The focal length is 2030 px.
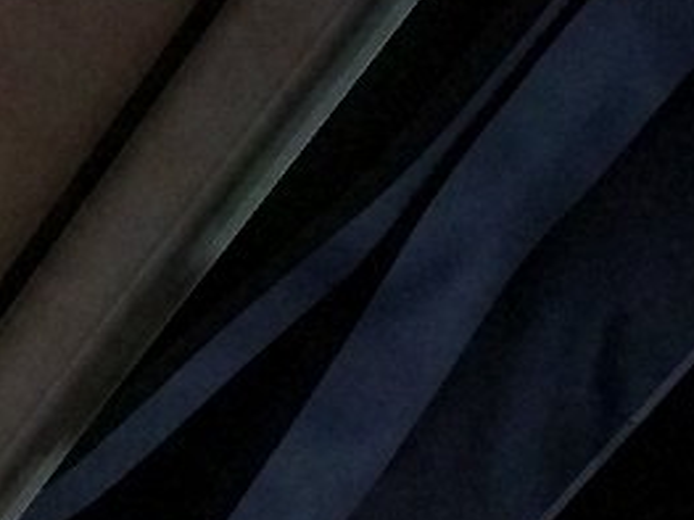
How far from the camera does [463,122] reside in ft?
1.058

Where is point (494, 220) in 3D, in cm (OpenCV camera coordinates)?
(2.3, -0.6, 32.3)

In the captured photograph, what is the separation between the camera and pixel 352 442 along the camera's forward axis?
12.76 inches

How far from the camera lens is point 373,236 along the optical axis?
12.81 inches

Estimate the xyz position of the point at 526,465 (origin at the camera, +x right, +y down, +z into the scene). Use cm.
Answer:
(2.8, 3.2, 32.2)

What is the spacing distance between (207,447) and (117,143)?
2.22 inches

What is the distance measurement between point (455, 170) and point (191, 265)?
10.1 cm

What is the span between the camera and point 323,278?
0.326 m

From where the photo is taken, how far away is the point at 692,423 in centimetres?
33.3

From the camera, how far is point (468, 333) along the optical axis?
0.327 m

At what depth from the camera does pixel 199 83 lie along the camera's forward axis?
0.314 metres

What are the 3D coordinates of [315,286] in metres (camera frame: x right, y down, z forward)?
(-0.005, 0.004, 0.326)

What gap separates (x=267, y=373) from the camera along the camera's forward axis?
1.097 feet

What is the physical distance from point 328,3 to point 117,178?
100 millimetres

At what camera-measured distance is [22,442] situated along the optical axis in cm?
23.6
